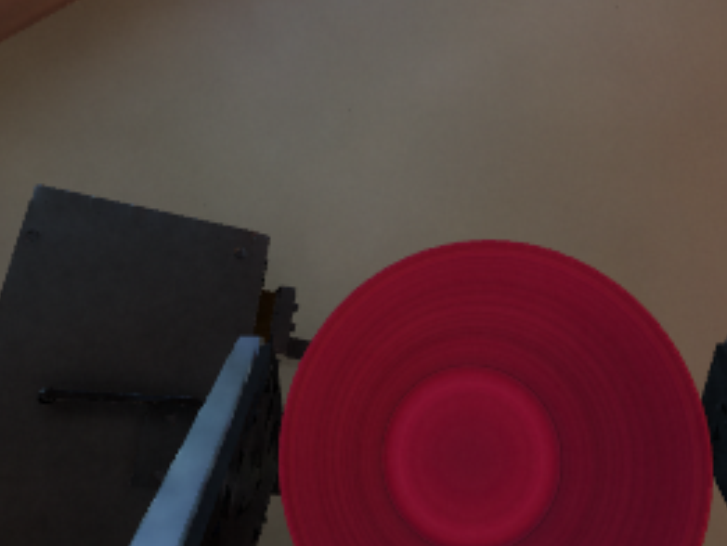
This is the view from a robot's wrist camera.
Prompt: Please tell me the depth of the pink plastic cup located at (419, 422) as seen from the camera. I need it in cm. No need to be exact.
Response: about 19 centimetres

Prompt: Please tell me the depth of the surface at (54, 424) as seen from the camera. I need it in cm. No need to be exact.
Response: about 22 centimetres

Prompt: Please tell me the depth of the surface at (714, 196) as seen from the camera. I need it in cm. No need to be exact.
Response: about 36 centimetres

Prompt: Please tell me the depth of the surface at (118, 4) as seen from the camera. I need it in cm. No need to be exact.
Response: about 44 centimetres

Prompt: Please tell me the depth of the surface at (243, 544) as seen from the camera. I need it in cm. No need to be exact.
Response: about 10 centimetres

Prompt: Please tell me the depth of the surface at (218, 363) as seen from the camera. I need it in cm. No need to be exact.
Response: about 25 centimetres

